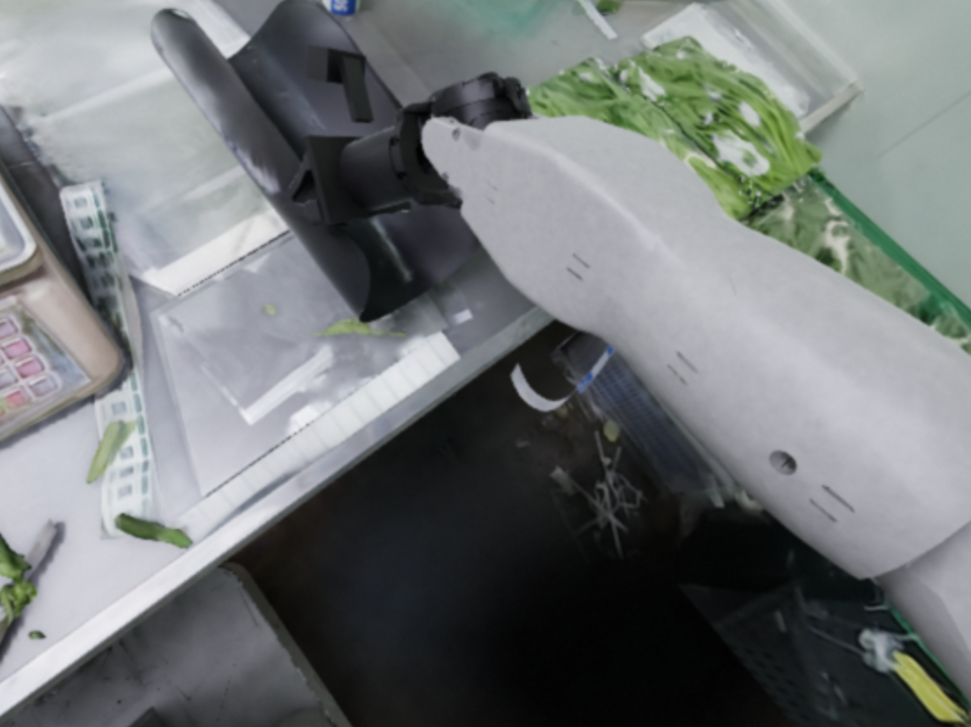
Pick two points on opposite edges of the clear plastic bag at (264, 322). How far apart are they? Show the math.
Actual size ≈ 18.8 cm
Edge pixels: (231, 275), (326, 411)
Size in pixels = sqrt((326 - 231)^2 + (411 - 275)^2) = 166 px
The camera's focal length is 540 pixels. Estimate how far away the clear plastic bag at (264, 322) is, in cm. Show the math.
Distance from the camera = focal length * actual size / size in pixels = 540 * 18.8 / 166 = 61.2 cm
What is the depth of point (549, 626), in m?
1.260
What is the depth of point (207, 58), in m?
0.519
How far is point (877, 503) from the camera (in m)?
0.198
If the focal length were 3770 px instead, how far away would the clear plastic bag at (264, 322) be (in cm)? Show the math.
Distance from the camera = focal length * actual size / size in pixels = 3770 * 18.8 / 166 = 427.0 cm
